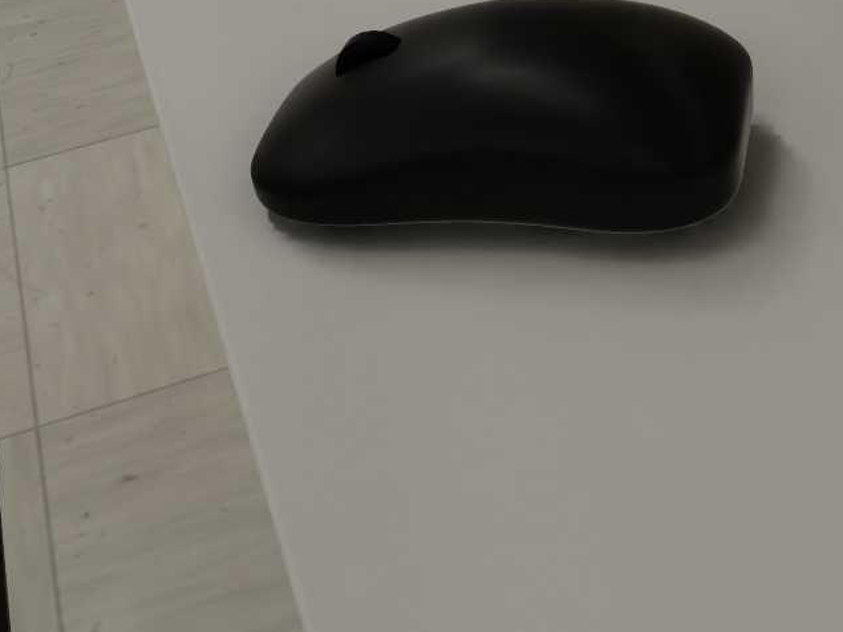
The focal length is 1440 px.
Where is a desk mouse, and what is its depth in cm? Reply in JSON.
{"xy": [558, 105], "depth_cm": 28.8}
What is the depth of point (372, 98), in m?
0.303
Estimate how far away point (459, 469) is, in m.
0.259
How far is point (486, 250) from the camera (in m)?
0.307
